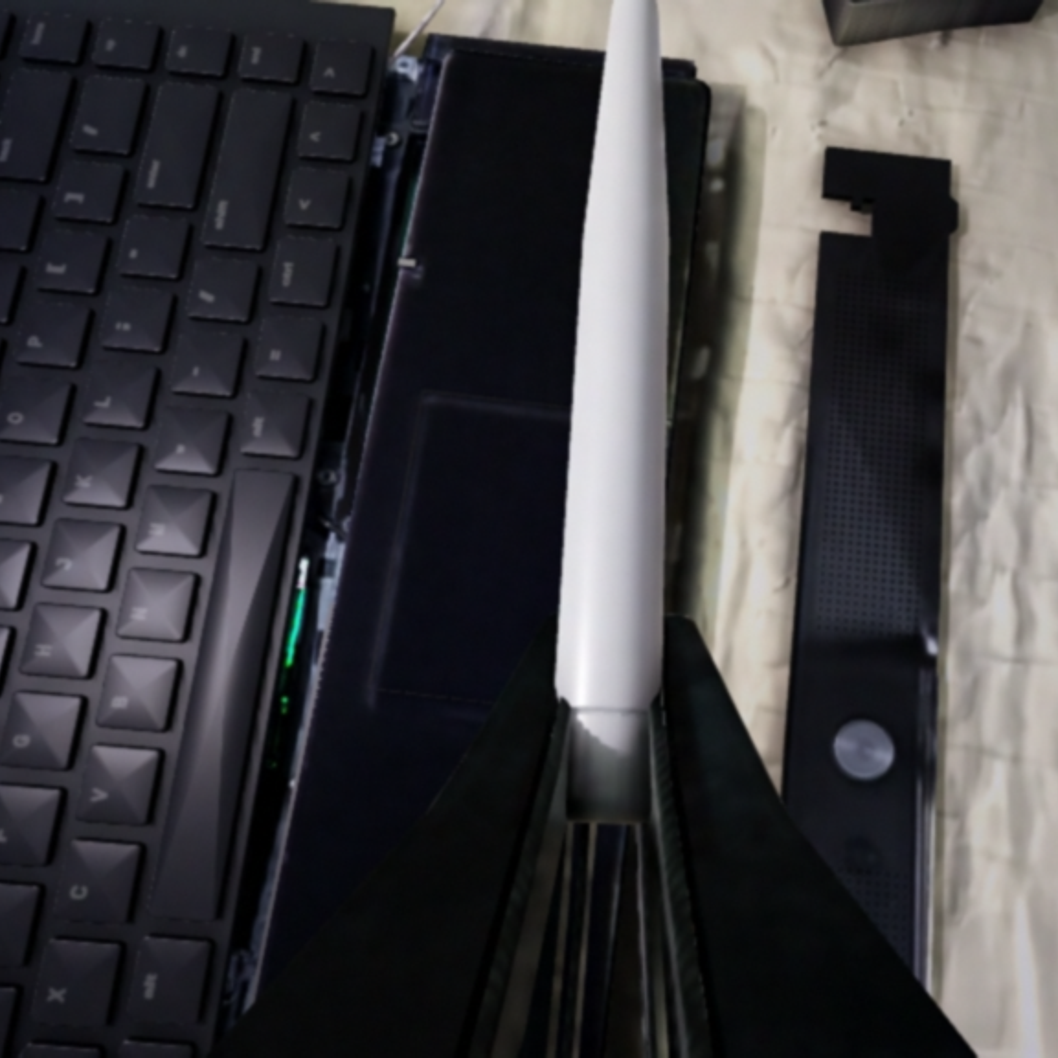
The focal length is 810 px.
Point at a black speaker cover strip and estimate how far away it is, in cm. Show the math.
Position in the image: (882, 805)
Opposite edges: (797, 567), (940, 572)
Apparent size = sqrt((940 - 797)**2 + (572 - 567)**2) = 143 px
True size ~ 3.8 cm
Depth = focal length * true size / apparent size = 810 * 3.8 / 143 = 21.5 cm
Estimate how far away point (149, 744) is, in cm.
18.6
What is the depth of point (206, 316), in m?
0.21
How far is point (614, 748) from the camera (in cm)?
7.2
